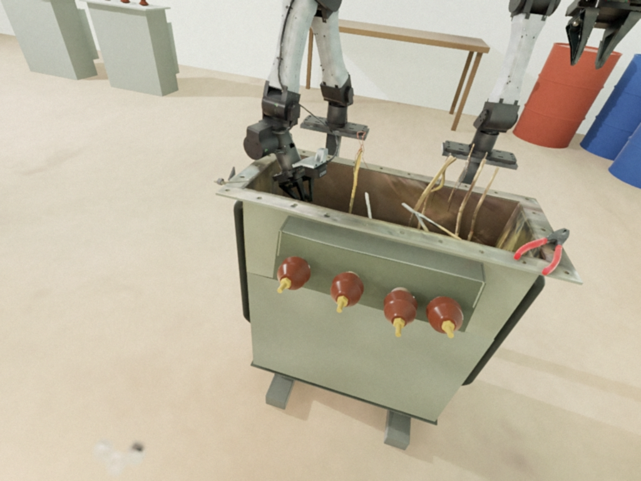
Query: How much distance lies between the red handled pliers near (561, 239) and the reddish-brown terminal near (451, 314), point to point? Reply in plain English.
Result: My estimate is 30.7 cm.
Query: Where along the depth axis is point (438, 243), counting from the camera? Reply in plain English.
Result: Looks like 64.6 cm.
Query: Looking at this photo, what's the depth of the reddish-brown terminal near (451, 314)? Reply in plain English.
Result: Around 60.9 cm.
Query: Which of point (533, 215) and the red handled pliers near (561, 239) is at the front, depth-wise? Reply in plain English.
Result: It's the red handled pliers near (561, 239).
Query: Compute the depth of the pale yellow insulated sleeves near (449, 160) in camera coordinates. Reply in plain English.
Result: Its depth is about 80.2 cm.
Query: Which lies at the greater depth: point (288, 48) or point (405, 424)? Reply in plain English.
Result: Point (405, 424) is further away.
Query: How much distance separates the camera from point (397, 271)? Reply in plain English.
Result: It's about 67.4 cm away.
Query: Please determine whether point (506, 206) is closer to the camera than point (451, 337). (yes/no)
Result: No.
